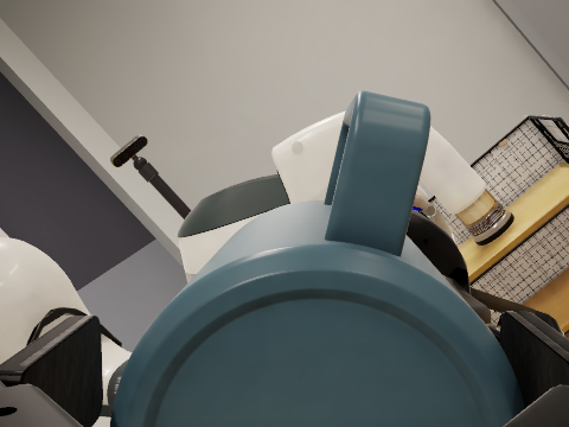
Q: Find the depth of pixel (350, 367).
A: 4.5 in
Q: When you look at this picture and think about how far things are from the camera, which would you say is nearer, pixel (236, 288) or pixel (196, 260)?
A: pixel (236, 288)
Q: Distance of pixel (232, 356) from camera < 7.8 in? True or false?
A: true
